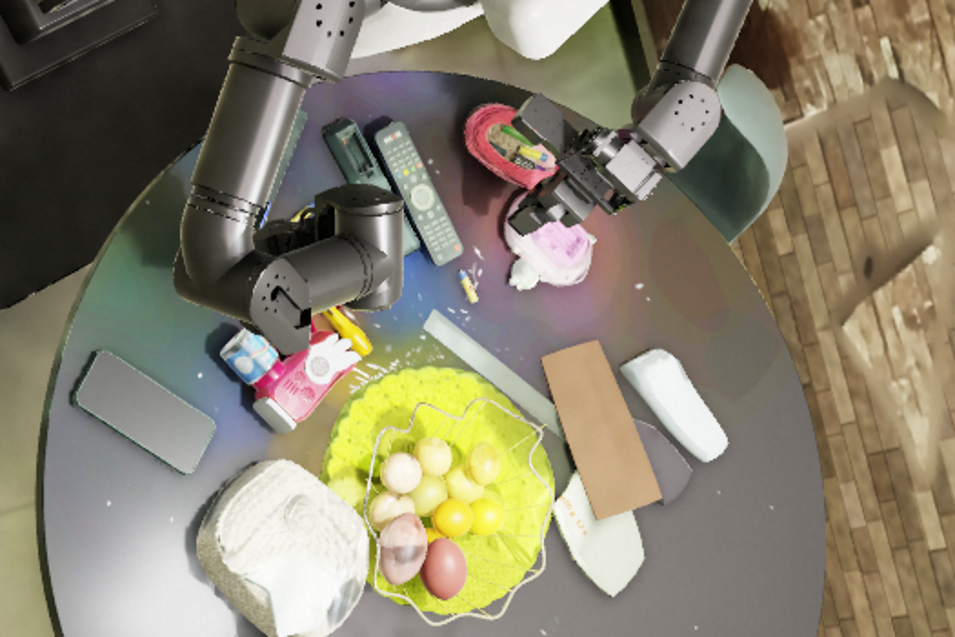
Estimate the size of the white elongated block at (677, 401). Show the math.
Actual size ≈ 16.8 cm
Endpoints: (640, 355), (720, 453)
Apparent size = √((720 - 640)² + (453 - 355)²) = 127 px
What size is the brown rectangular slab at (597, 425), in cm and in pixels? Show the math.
Actual size ≈ 22.3 cm
Endpoints: (568, 347), (630, 511)
Apparent size = √((630 - 568)² + (511 - 347)²) = 175 px
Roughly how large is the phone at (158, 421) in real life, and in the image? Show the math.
Actual size ≈ 17.7 cm
Endpoints: (84, 373), (203, 451)
Apparent size = √((203 - 84)² + (451 - 373)²) = 142 px
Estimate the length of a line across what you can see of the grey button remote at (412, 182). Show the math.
Actual size ≈ 18.8 cm
Endpoints: (385, 127), (450, 260)
Apparent size = √((450 - 385)² + (260 - 127)²) = 148 px
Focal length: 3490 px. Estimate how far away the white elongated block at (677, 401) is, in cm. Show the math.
Depth = focal length · actual size / apparent size = 3490 · 16.8 / 127 = 461.7 cm
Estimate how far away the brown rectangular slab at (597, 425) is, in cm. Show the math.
Depth = focal length · actual size / apparent size = 3490 · 22.3 / 175 = 444.7 cm
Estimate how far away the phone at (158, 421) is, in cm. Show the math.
Depth = focal length · actual size / apparent size = 3490 · 17.7 / 142 = 435.0 cm
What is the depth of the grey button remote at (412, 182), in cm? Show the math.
Depth = focal length · actual size / apparent size = 3490 · 18.8 / 148 = 443.3 cm
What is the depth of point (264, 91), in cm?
370.0
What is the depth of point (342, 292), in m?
3.88
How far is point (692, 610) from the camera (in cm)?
451.4
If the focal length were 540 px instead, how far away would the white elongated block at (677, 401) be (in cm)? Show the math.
Depth = focal length · actual size / apparent size = 540 · 16.8 / 127 = 71.4 cm
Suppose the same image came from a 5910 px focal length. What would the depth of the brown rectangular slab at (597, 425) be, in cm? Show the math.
Depth = focal length · actual size / apparent size = 5910 · 22.3 / 175 = 753.1 cm
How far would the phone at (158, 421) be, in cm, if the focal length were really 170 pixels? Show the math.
Depth = focal length · actual size / apparent size = 170 · 17.7 / 142 = 21.2 cm
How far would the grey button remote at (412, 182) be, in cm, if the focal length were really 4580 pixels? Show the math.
Depth = focal length · actual size / apparent size = 4580 · 18.8 / 148 = 581.8 cm
